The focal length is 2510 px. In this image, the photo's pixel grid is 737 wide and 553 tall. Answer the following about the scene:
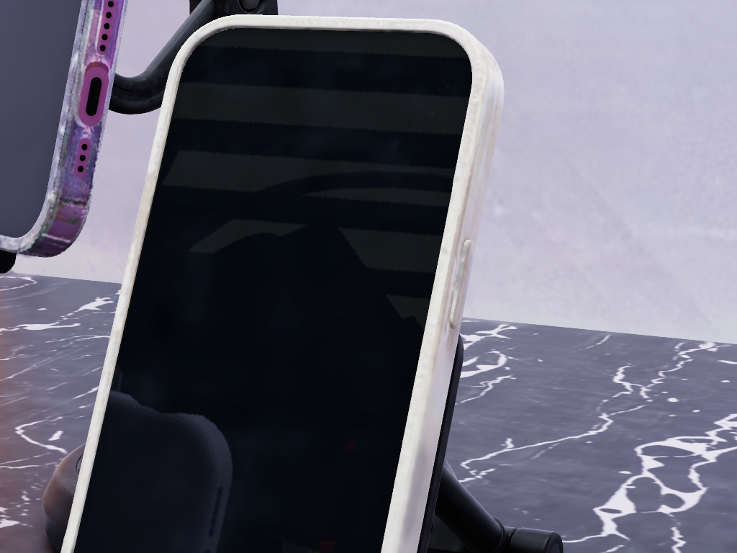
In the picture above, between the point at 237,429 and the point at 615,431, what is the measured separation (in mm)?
287

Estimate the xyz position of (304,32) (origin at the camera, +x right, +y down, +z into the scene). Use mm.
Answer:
(-13, -52, 530)

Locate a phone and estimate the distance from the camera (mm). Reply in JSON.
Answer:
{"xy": [336, 369], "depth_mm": 503}

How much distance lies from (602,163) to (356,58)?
417 mm

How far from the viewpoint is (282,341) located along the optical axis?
51.0cm

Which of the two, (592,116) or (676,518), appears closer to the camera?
(676,518)

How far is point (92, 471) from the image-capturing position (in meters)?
0.521

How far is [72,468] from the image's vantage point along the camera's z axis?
2.258ft

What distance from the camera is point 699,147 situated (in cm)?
91.0

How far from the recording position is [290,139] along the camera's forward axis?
523 millimetres

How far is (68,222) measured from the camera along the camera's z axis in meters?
0.563

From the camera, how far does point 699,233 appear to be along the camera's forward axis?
3.009 ft

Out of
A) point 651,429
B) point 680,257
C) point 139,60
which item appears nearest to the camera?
point 651,429

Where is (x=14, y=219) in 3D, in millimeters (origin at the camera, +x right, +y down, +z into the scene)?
(-81, -13, 573)

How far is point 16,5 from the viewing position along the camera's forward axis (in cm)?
58.6

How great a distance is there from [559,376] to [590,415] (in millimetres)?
50

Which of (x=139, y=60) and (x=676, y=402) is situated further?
(x=139, y=60)

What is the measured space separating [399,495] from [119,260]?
0.564 m
